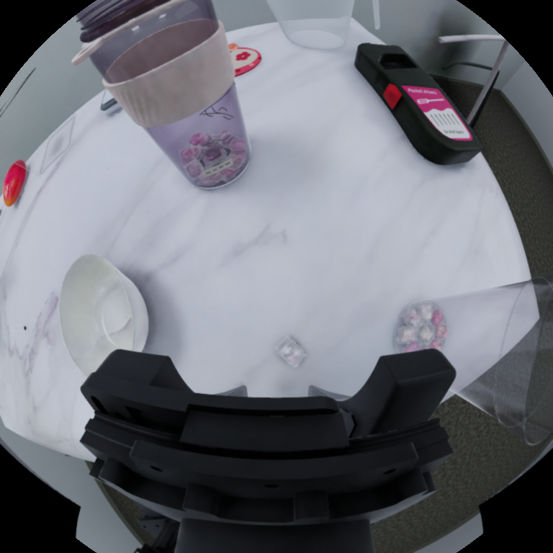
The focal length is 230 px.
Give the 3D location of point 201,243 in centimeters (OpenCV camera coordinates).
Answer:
(-7.2, -3.1, 20.7)

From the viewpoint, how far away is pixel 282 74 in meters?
0.232

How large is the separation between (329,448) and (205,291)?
0.188 metres

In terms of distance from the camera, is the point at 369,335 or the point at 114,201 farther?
the point at 114,201

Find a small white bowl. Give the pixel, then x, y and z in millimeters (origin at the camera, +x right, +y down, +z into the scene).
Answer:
[102, 291], at (-195, 17, 202)

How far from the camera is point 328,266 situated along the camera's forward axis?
7.80 inches

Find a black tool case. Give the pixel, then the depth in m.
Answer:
[424,96], 0.176 m

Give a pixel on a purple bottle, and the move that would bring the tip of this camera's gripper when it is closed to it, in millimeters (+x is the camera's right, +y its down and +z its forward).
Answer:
(193, 86), offset (-47, -187, -59)

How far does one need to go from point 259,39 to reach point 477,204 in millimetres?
445

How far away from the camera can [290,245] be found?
0.202 meters

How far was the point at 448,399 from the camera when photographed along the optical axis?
0.872 metres

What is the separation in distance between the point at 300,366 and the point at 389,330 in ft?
0.290

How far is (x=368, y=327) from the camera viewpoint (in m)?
0.190

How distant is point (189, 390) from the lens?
0.059 m

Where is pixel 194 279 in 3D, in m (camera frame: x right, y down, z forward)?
(-0.077, 0.002, 0.204)

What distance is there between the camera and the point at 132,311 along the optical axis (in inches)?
6.04

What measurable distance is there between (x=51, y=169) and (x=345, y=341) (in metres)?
0.565

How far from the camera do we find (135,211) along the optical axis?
0.217 metres

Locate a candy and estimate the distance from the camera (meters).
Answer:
(288,344), 0.184 meters

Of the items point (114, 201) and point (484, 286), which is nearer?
point (484, 286)

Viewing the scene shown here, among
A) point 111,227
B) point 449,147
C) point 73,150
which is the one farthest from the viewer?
point 73,150
